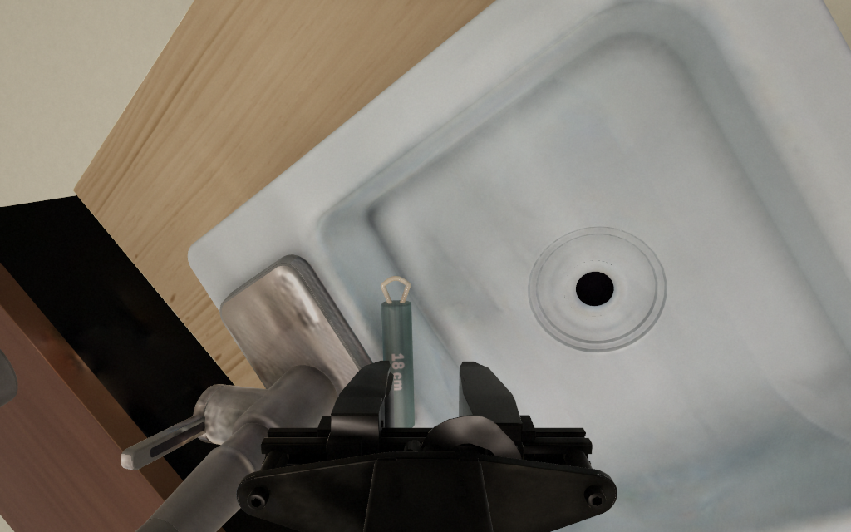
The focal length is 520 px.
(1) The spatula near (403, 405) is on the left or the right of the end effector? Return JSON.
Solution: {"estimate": "left"}
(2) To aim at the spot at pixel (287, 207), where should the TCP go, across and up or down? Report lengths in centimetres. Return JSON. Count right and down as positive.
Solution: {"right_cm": -6.3, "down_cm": -6.7}
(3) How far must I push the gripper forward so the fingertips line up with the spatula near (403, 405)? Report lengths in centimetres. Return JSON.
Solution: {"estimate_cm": 2.5}
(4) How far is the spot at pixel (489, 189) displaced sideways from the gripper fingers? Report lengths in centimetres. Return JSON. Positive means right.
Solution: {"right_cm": 3.2}
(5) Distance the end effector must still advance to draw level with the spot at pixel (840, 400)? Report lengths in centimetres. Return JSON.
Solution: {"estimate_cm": 2.3}
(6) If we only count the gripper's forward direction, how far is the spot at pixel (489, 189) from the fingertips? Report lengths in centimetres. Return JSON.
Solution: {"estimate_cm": 7.6}
